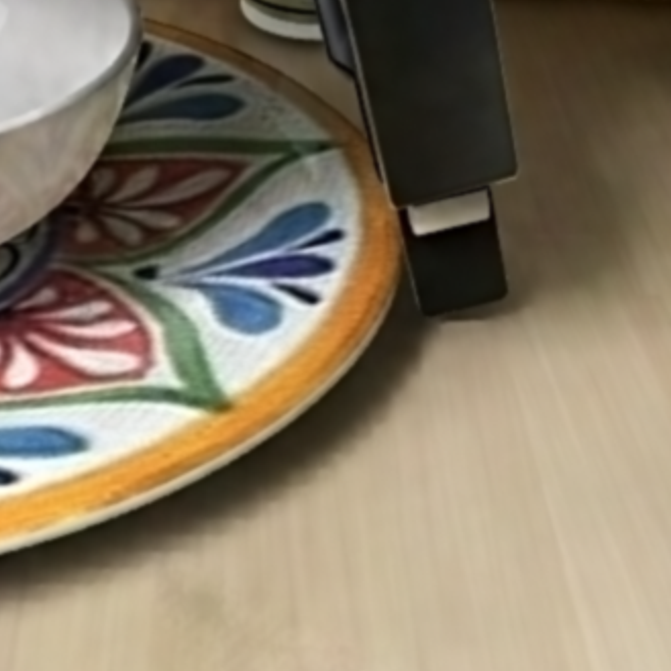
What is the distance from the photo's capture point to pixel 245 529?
272 millimetres

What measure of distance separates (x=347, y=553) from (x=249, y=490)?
0.086ft

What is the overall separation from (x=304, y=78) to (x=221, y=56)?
4.2 cm

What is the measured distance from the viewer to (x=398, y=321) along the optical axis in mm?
337

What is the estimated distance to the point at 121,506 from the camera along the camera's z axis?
0.817 ft

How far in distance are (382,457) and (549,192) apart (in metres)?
0.13

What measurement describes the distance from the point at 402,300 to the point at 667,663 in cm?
12.5

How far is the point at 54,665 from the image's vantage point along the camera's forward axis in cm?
24.0

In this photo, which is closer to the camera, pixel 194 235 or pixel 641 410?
pixel 641 410

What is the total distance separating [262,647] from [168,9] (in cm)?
30.1

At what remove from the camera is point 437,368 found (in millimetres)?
322

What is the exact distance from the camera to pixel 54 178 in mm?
295

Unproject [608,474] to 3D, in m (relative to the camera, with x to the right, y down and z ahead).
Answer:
(0.057, 0.029, 0.293)

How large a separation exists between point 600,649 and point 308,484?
0.07 meters

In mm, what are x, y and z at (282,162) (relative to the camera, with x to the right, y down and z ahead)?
(-14, -45, 368)

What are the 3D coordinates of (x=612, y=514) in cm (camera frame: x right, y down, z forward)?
(5.6, 3.6, 28.2)

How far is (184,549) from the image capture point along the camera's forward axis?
0.27m

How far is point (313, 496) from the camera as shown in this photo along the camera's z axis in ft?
0.92

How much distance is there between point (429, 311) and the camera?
0.33 m
